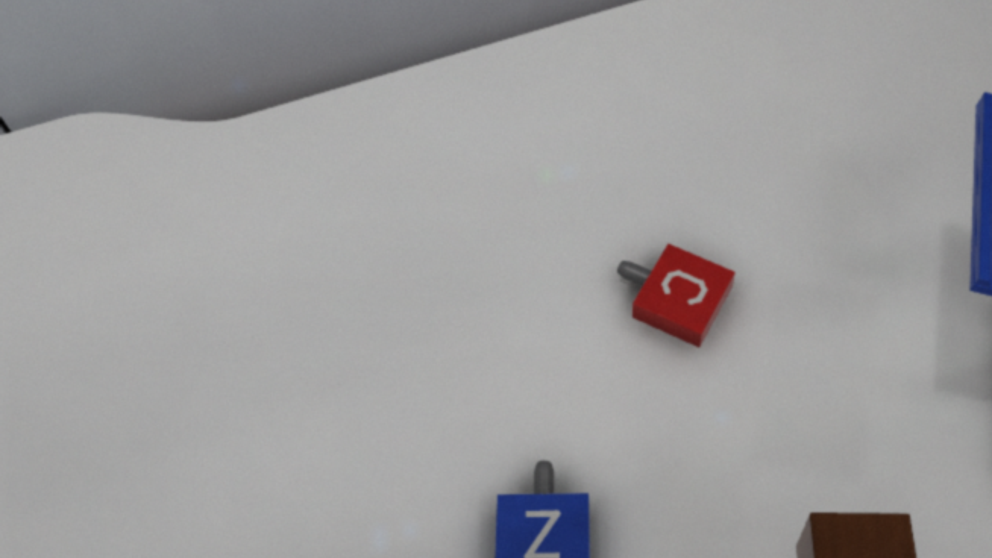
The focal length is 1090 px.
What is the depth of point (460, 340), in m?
0.347
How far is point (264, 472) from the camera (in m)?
0.323
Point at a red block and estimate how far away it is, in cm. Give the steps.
Pixel: (683, 275)
Edges: (619, 266), (719, 310)
Apparent span = √((719 − 619)² + (310 − 266)²) = 109 px
True span ≈ 3.5 cm
Depth = focal length × true span ÷ apparent span = 1090 × 3.5 ÷ 109 = 35.0 cm
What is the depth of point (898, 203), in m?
0.374
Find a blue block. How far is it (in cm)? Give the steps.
Pixel: (554, 531)
Edges: (496, 524), (590, 524)
Apparent span = 590 − 496 = 94 px
True span ≈ 2.6 cm
Depth = focal length × true span ÷ apparent span = 1090 × 2.6 ÷ 94 = 30.1 cm
